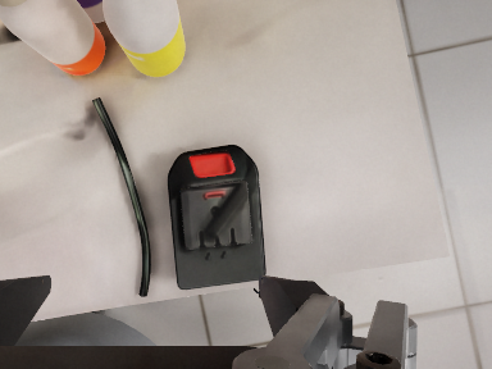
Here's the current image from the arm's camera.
Along the gripper's forward direction, how far do the fingertips have left to the black drill battery seen at 224,183? Something like 132 millimetres.
Alignment to the black flexible tube seen at 121,153, two components please: lateral and vertical. Correction is 48 millimetres left and 63 millimetres up.
Tell me the sideways distance I'd have to cover to line up with the black drill battery seen at 224,183. Should be 39 millimetres right.
As the gripper's camera sees it, which way, up or down, to aim at the black drill battery seen at 224,183? Up.
